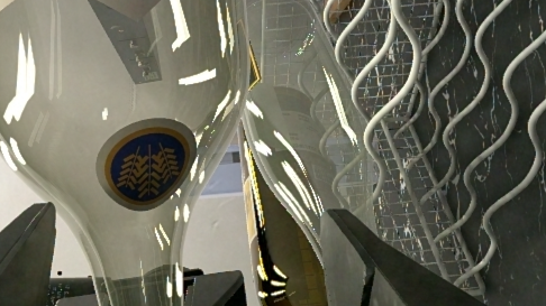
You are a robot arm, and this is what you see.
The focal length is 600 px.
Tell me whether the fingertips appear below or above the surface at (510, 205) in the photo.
The fingertips appear below the surface at (510, 205) in the photo.
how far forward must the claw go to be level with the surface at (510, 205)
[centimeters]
22.3 cm.
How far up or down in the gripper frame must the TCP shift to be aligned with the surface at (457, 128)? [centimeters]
It's 3.7 cm down.
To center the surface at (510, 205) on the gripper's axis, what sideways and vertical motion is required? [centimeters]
You'd move 22.8 cm right and 7.1 cm down.
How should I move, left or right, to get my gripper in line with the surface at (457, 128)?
The answer is right.
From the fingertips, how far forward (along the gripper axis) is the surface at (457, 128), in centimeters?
I'd say 30.8 cm.
